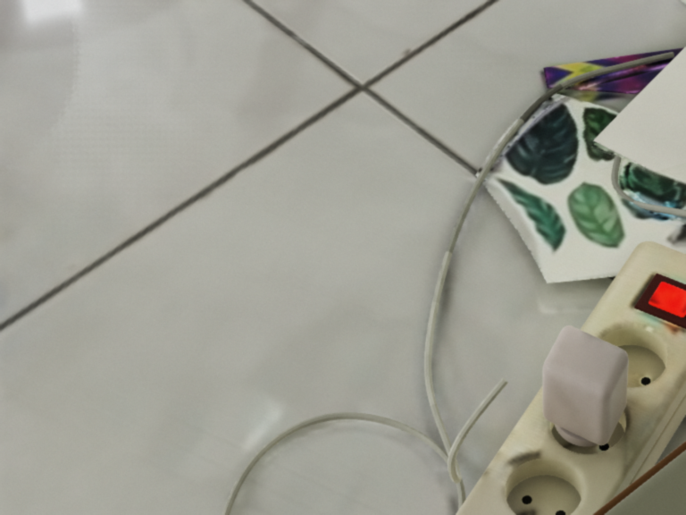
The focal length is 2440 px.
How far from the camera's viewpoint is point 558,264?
4.232 feet

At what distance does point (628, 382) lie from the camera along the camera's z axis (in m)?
1.22

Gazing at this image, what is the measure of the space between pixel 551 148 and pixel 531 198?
0.133 ft

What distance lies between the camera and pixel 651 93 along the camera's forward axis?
1.38m

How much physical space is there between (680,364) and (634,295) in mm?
49

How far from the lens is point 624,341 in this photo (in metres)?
1.23

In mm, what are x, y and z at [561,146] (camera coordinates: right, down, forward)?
(121, -62, 1356)

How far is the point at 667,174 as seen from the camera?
4.379 ft

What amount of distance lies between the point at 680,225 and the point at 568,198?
0.211 feet

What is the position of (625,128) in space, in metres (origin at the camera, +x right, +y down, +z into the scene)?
(0.157, -0.072, 1.359)

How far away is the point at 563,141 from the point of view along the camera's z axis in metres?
1.36

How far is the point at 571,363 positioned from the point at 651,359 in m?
0.09

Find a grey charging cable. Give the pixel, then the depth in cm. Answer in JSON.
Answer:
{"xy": [500, 384], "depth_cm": 114.3}

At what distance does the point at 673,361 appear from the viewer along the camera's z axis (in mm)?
1209

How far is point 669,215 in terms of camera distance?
1310 millimetres

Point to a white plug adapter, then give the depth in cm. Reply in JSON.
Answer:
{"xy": [586, 371], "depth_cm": 114.5}

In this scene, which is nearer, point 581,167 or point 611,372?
point 611,372

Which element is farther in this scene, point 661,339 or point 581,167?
point 581,167

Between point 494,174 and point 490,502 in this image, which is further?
point 494,174
